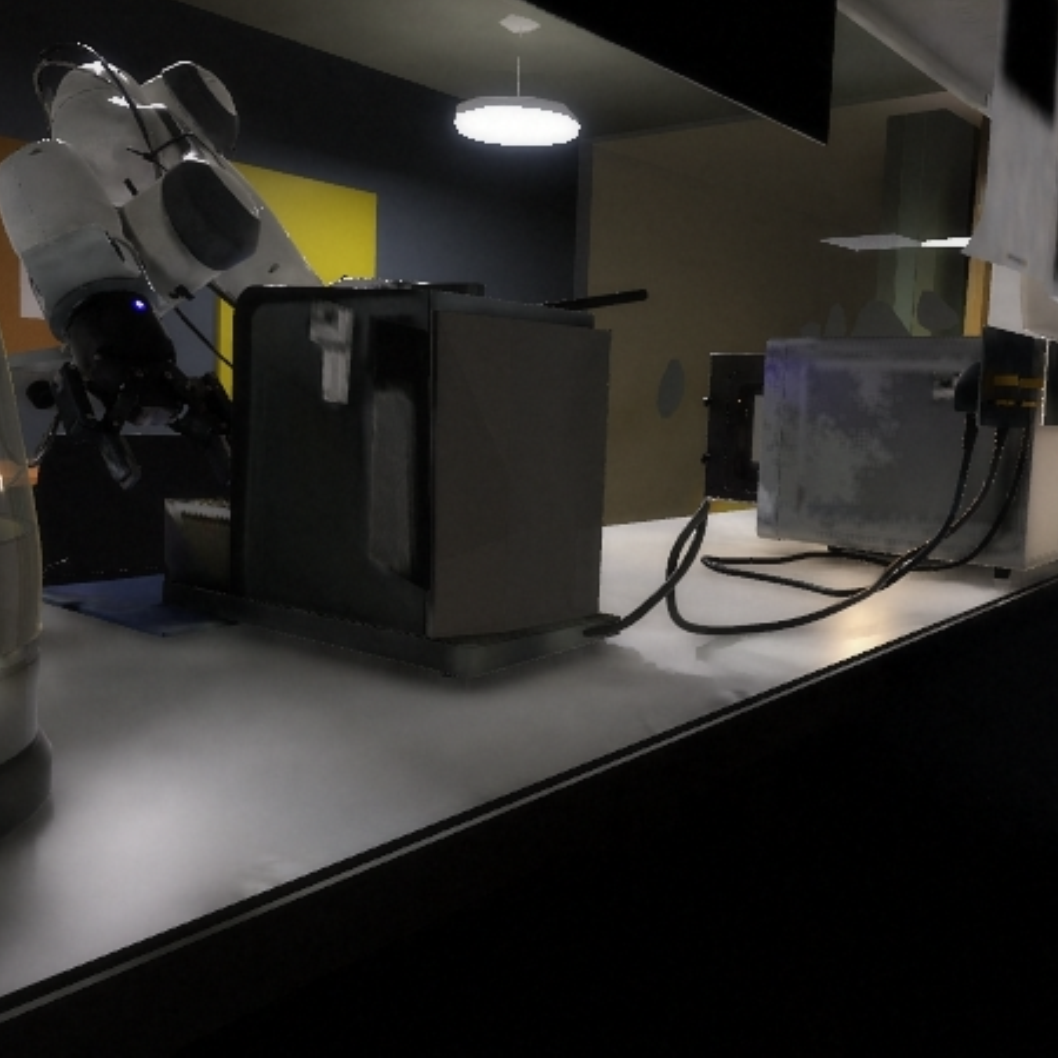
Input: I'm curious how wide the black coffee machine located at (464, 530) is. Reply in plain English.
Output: The black coffee machine located at (464, 530) is approximately 262 millimeters in width.
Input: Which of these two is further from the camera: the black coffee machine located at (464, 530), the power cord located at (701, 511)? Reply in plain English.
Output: Given the black coffee machine located at (464, 530) and the power cord located at (701, 511), the farther one from the lens is the power cord.
